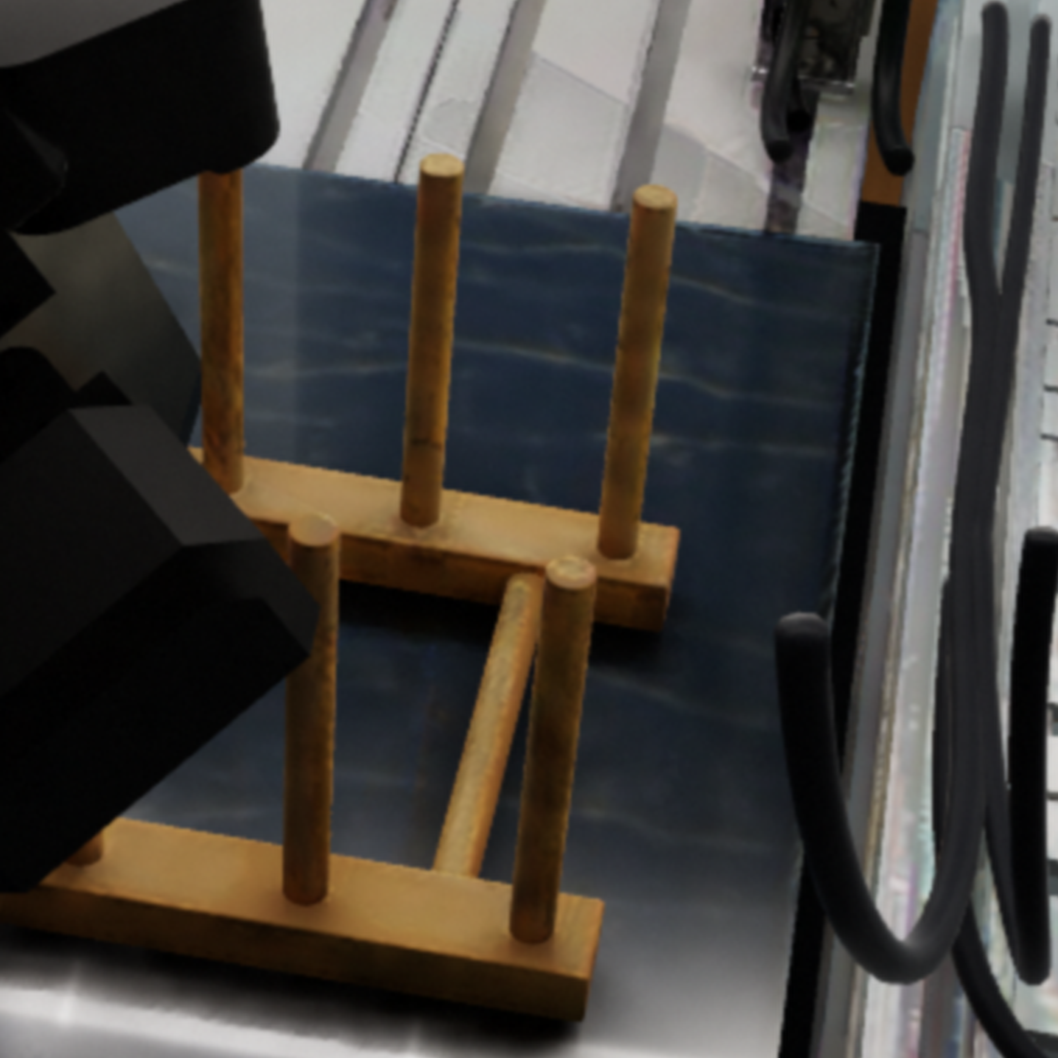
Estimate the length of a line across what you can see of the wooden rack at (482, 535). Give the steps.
True size ~ 16.0 cm
Opposite edges: (288, 973), (454, 157)
Apparent size = sqrt((454 - 288)**2 + (973 - 157)**2) = 833 px
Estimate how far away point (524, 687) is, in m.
0.587
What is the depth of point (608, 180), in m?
0.740
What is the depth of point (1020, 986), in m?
0.476
